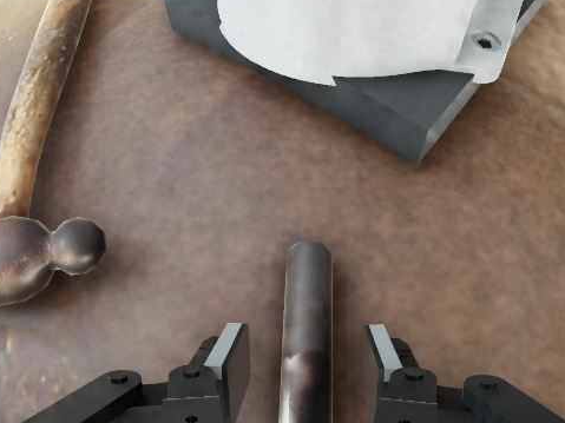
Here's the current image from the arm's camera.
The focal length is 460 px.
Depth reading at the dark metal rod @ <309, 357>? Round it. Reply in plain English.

It's about 6 inches away.

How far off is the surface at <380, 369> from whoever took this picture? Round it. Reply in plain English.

I'd estimate 4 inches.

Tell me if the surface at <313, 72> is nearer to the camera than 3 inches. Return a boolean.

false

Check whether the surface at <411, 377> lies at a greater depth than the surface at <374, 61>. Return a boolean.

false

